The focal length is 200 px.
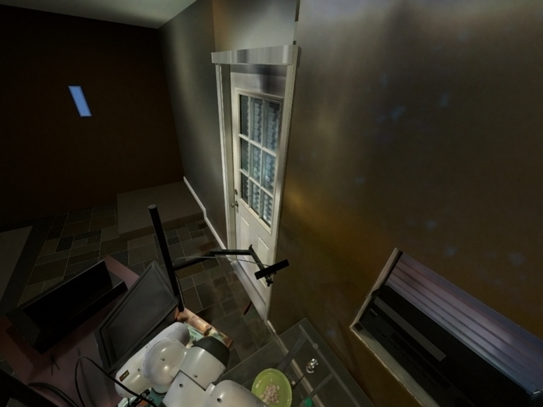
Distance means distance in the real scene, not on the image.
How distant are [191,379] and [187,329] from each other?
35.1 centimetres

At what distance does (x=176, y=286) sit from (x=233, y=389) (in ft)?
2.582

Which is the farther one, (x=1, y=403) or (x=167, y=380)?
(x=1, y=403)

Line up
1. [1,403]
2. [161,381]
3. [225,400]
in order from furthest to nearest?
[1,403], [161,381], [225,400]

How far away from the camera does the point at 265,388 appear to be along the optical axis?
3.158 ft

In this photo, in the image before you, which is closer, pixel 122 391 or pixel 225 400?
pixel 225 400

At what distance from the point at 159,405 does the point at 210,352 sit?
0.470 feet

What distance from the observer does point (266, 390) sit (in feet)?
3.129

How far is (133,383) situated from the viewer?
25.92 inches

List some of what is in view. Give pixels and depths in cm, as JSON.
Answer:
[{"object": "green plate", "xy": [269, 373], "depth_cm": 101.2}]

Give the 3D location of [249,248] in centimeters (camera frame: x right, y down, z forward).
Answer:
(-12.5, 25.4, 115.2)

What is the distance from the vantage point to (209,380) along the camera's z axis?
514 millimetres

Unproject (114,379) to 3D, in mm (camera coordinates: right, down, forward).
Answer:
(-373, 419, 483)

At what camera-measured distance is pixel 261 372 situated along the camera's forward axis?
1000 millimetres

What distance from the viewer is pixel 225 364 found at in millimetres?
558

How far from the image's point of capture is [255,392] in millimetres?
948

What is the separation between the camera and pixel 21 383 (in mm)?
631

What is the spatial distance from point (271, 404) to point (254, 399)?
58.1 cm
